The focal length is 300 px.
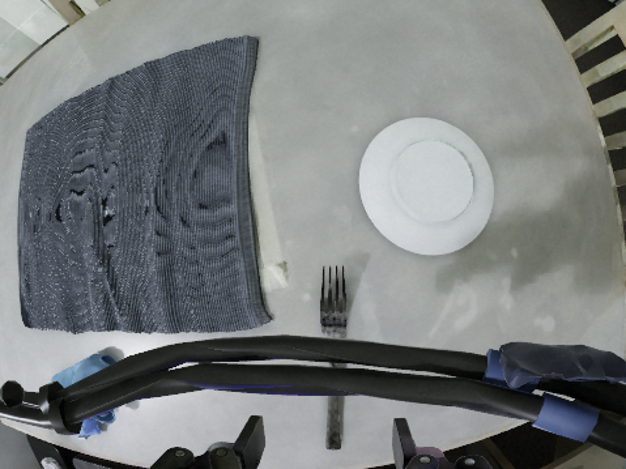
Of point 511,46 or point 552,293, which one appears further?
point 511,46

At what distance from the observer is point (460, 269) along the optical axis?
26.2 cm

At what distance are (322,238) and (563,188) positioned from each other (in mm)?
282

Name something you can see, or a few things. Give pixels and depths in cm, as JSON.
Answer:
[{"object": "fork", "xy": [335, 325], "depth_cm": 26.7}, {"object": "dark placemat", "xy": [181, 235], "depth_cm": 28.5}, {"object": "white plate", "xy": [403, 166], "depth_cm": 26.0}]

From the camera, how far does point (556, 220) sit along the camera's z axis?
0.834 feet

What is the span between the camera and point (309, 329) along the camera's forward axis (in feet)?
0.89

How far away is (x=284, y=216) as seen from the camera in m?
0.28

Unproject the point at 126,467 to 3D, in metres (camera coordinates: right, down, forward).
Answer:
(-0.318, 0.361, 0.316)

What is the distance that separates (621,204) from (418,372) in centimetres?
157.5

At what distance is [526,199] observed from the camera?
0.26 m

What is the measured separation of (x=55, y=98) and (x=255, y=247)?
0.45 m

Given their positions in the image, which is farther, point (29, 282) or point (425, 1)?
point (29, 282)

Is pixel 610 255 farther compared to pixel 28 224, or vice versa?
pixel 28 224

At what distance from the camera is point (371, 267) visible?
0.887 feet

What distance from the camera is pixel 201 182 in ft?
0.94

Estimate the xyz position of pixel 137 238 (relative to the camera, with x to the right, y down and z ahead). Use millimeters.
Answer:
(-192, 1, 291)

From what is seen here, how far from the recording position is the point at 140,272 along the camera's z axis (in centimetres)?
28.8

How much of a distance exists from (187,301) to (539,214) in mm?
379
